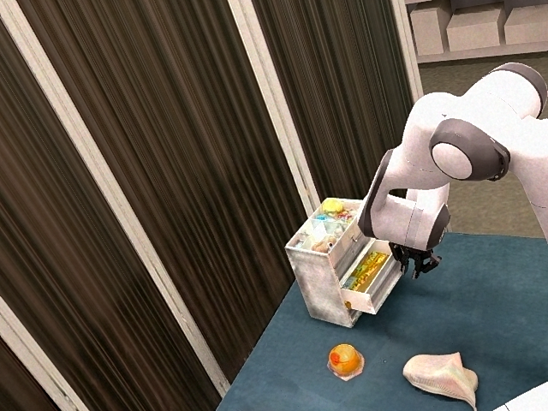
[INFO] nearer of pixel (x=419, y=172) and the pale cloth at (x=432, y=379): Pixel (x=419, y=172).
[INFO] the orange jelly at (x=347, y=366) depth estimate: 143.2 centimeters.
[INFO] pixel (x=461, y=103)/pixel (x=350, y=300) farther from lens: Pixel (x=350, y=300).
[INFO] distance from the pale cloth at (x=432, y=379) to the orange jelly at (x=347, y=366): 20.3 centimeters.
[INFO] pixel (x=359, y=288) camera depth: 151.5 centimeters.
